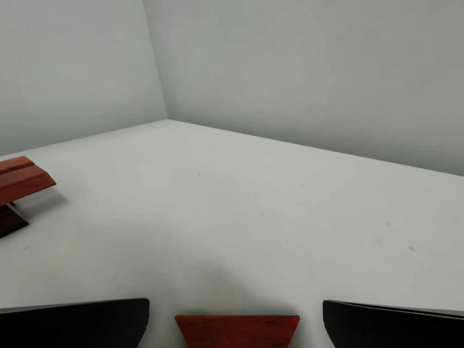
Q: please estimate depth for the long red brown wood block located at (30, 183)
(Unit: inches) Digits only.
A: 4.9
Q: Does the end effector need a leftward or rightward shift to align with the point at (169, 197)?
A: left
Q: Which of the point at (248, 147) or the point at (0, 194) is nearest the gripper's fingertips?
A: point at (0, 194)
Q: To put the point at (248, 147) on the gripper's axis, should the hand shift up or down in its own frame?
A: up
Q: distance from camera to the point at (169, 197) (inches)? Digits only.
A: 6.7
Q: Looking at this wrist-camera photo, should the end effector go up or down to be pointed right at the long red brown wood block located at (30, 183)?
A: up
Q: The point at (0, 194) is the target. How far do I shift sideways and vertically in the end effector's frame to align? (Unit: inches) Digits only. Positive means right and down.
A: (-7.4, -1.5)
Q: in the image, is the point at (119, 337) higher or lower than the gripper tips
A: Lower
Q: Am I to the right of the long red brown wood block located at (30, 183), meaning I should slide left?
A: Yes
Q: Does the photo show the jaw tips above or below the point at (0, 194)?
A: Below
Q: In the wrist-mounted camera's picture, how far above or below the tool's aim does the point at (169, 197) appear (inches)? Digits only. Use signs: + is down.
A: -0.9
